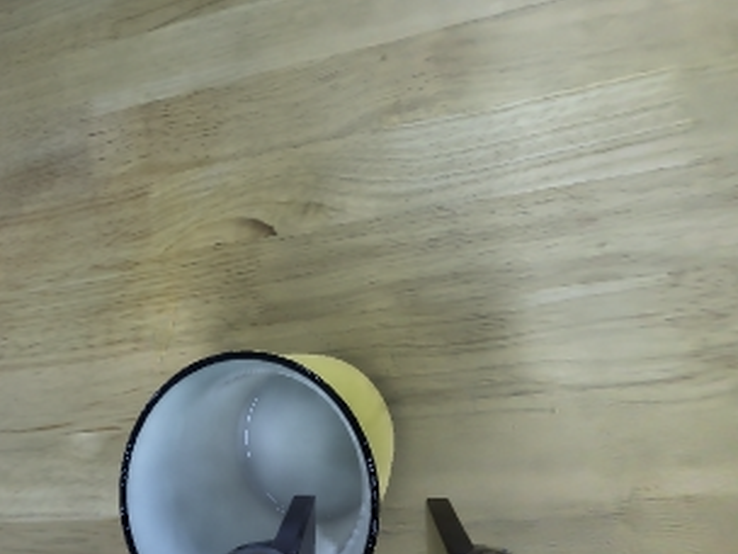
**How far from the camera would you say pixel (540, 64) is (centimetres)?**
22.7cm

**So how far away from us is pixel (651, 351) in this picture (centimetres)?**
20.0cm

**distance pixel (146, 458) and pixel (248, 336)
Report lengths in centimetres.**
9.2cm

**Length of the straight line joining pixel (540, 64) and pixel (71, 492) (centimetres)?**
36.4cm

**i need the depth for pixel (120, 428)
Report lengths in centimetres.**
24.6cm

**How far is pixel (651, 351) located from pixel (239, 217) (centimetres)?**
22.7cm

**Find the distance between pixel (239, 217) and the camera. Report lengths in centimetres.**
24.9cm

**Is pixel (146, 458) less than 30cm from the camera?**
yes

